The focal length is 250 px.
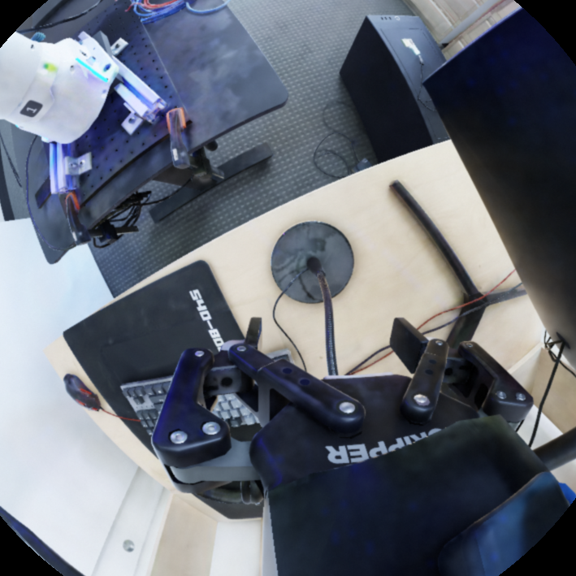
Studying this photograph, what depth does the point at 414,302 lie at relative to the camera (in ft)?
1.299

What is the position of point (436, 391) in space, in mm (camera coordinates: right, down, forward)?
(52, 36, 73)

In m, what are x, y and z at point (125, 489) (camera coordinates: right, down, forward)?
(-0.656, 0.837, 0.644)

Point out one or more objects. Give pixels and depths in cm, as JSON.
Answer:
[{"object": "black desk lamp", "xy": [304, 239], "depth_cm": 33.8}]

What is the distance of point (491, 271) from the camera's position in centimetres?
38.6

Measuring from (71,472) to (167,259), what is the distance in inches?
40.80

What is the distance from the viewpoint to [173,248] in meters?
1.100

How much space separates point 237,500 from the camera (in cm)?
48.3

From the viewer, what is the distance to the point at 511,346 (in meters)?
0.445

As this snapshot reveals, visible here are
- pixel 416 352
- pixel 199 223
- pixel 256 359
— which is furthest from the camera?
pixel 199 223

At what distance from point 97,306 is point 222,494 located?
3.382 ft

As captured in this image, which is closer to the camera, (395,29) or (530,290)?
(530,290)

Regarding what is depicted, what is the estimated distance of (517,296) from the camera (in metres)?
0.386

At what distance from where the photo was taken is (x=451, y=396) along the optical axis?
1.178ft

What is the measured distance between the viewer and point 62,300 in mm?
794

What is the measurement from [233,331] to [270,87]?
1.326ft

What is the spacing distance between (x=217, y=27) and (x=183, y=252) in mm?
970

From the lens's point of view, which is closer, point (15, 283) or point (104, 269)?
point (15, 283)
